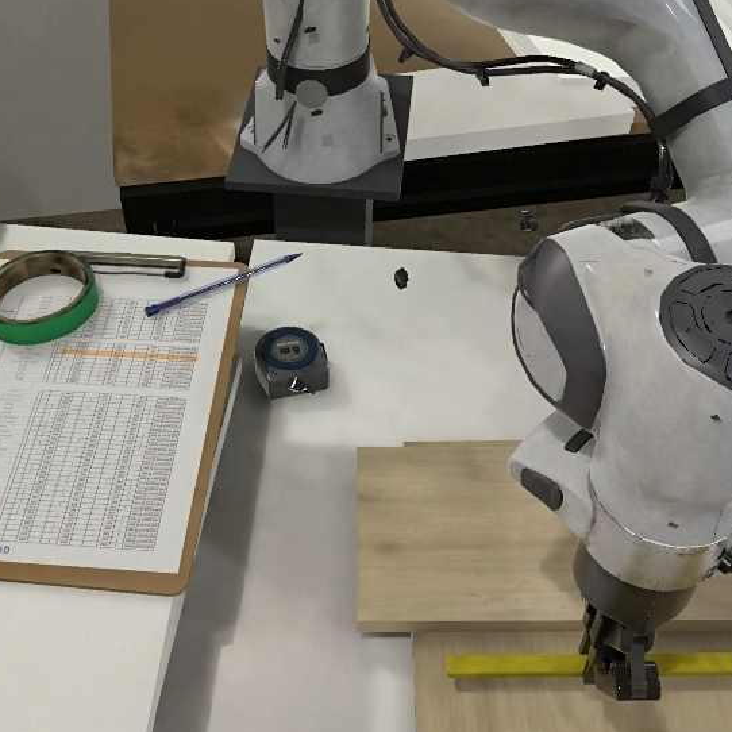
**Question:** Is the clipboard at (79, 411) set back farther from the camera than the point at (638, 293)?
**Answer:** yes

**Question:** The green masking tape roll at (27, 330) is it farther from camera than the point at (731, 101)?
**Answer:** yes

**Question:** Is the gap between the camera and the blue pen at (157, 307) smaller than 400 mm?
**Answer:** no

